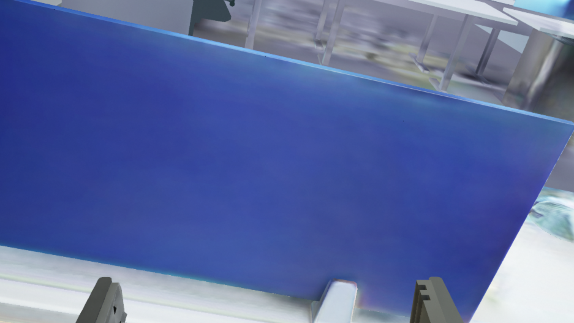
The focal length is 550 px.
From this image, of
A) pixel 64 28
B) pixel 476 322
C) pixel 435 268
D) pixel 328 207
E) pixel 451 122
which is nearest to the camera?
pixel 64 28

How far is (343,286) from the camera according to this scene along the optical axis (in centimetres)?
67.5

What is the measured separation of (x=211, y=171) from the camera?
601mm

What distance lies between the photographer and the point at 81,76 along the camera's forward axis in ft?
1.788

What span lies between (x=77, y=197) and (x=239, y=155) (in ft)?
0.632

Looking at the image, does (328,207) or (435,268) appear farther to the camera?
(435,268)

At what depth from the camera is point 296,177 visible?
1.988ft

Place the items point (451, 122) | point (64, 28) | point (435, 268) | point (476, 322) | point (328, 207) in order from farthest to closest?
point (476, 322) → point (435, 268) → point (328, 207) → point (451, 122) → point (64, 28)

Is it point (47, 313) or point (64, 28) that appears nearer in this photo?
point (64, 28)

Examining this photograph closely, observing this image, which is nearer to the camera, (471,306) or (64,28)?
(64,28)

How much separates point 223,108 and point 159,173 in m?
0.108

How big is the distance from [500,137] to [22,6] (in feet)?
1.626

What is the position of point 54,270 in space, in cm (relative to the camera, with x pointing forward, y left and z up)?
(67.1, 28.7, -13.5)

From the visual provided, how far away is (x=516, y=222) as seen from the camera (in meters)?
0.640

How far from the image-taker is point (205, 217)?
0.631m

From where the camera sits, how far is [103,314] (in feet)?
0.458

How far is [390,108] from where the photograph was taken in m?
0.567

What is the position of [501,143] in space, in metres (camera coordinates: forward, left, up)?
(0.589, -0.229, 0.019)

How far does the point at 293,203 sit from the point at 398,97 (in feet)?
0.550

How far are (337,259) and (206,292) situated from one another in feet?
0.576

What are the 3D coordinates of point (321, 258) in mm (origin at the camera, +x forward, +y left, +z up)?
(663, -42, -118)

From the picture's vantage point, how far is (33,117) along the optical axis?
0.566 metres

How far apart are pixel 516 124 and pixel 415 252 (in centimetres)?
19.1
